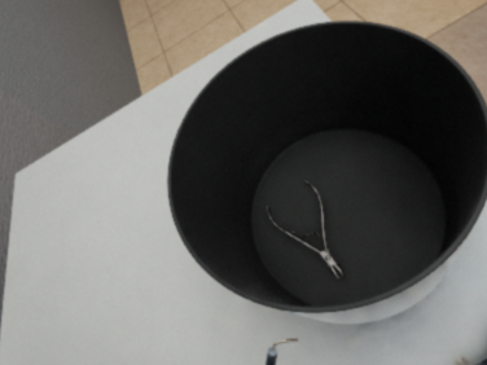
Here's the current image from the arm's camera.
<question>Tell me if the black round pot is wider than 10 centimetres.</question>
<answer>yes</answer>
<question>the depth at the silver nipper pliers in centimeters?</question>
<answer>It's roughly 30.8 centimetres from the lens.</answer>
